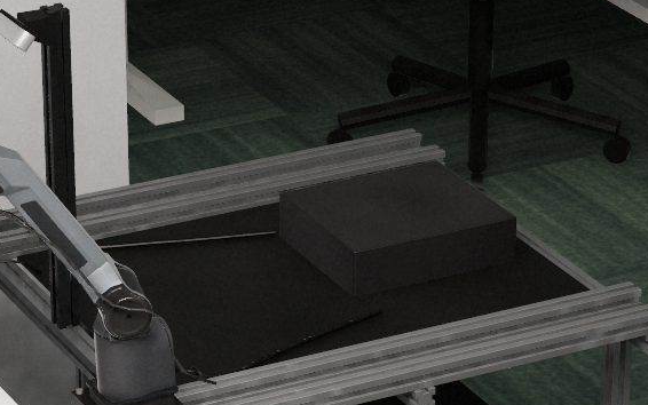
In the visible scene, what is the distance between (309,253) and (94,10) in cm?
72.4

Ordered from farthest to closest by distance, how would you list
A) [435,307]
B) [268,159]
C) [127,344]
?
1. [268,159]
2. [435,307]
3. [127,344]

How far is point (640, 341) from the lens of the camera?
4.279m

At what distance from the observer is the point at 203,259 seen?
4457 millimetres

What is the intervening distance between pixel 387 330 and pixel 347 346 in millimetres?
73

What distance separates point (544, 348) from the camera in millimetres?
4184

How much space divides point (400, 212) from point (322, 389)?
47.1 cm

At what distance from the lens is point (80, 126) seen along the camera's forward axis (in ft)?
16.458

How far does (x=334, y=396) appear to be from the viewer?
4.050 meters

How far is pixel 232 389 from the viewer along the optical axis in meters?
4.054

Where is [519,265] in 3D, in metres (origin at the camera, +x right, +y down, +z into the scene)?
(0.274, 0.089, 4.439)

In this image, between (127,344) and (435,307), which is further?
(435,307)

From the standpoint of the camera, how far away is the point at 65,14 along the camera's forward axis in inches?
161.00

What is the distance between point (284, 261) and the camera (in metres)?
4.451

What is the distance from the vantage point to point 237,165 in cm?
470.4

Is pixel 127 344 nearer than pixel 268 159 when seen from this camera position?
Yes

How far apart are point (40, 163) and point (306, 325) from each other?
86.5cm

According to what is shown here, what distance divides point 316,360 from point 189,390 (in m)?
0.188

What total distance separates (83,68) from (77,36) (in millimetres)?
57

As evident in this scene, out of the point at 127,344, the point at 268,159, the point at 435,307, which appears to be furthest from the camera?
the point at 268,159

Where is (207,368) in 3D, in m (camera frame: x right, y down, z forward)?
(-0.153, 0.219, 4.144)

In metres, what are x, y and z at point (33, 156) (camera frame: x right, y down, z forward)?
(-0.457, -0.073, 4.967)
